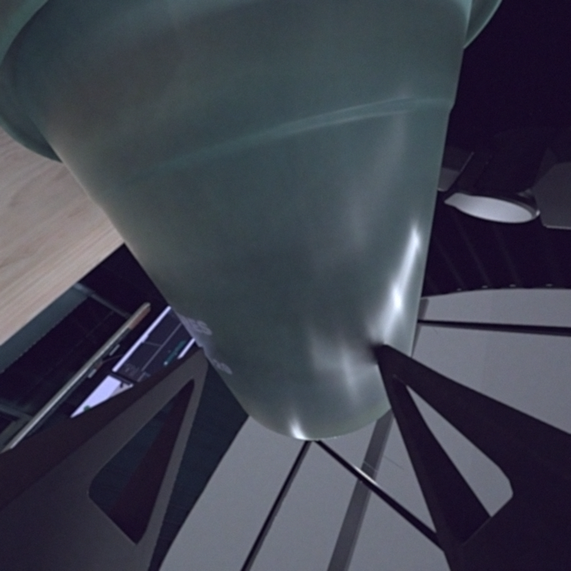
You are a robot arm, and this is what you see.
Question: Which is the more faraway one, the surface at (468, 289) or the surface at (441, 478)?
Answer: That would be the surface at (468, 289).

Question: Which is the more faraway one, the surface at (159, 295) or the surface at (376, 330)?
Answer: That would be the surface at (159, 295).

Question: Which is the more faraway one, the surface at (164, 222) or the surface at (385, 11)?
Answer: That would be the surface at (164, 222).

Question: Please tell me the depth of the surface at (14, 97) as seen from the camera. Measure in meters.
Answer: Roughly 0.066 m.

Question: how far is the surface at (14, 97) from the surface at (441, 478) in real life
Measure in meters.
Answer: approx 0.191 m

Question: How far is it from the surface at (376, 330) over to the surface at (159, 295), in meters?
Answer: They're about 1.837 m apart.

